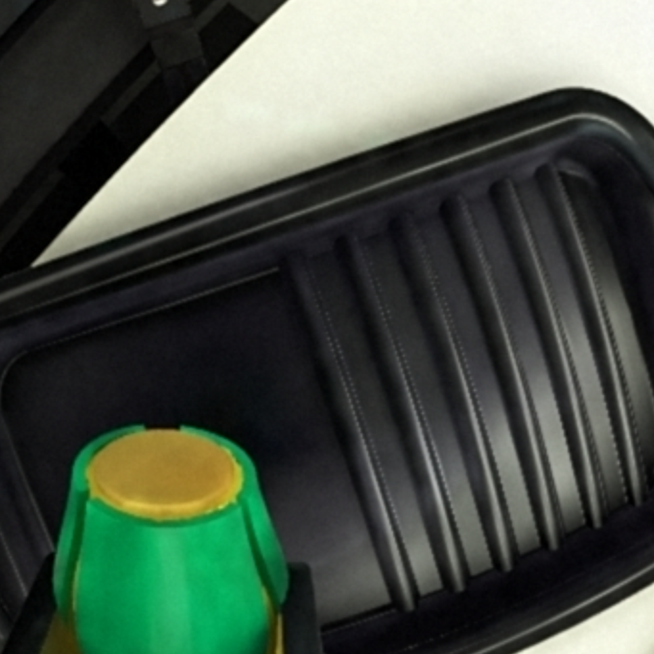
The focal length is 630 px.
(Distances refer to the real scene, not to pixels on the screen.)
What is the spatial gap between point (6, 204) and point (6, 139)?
2.7 cm

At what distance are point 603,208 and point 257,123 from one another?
11.5 cm

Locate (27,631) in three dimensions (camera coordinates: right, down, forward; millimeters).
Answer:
(-48, 54, 91)

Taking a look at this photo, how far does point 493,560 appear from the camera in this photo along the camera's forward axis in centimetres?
19.3

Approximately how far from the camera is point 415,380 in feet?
0.618

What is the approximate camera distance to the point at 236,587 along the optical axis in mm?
96

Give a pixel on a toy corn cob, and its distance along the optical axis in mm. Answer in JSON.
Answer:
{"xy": [163, 651], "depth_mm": 92}

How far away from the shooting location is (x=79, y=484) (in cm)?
9.5

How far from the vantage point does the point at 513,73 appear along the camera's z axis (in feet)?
0.626

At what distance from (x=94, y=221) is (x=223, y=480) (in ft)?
0.372

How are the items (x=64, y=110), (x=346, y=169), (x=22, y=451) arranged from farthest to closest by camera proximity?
1. (x=64, y=110)
2. (x=22, y=451)
3. (x=346, y=169)

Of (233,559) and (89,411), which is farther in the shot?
(89,411)

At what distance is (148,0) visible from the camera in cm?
18.0

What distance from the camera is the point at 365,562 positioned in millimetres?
190

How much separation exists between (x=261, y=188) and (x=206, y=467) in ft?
0.266

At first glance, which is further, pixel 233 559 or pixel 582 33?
pixel 582 33

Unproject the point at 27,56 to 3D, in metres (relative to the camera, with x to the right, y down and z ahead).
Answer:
(-0.121, -0.108, 0.219)

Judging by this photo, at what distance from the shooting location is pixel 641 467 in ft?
0.639
